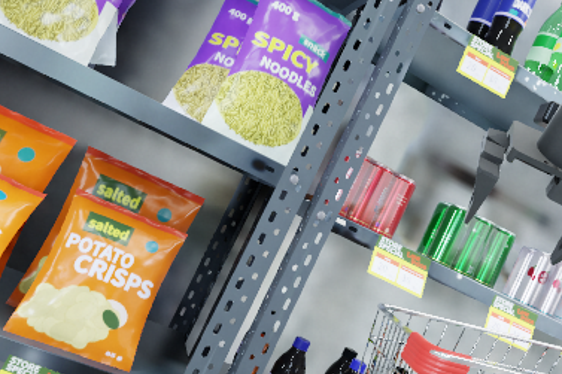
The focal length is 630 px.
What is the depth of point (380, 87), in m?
1.012
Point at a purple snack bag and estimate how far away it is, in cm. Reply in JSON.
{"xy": [60, 3], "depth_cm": 96.1}
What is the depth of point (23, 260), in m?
1.223
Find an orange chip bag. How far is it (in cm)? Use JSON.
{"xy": [93, 273], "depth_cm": 94.7}
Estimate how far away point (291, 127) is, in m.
1.041
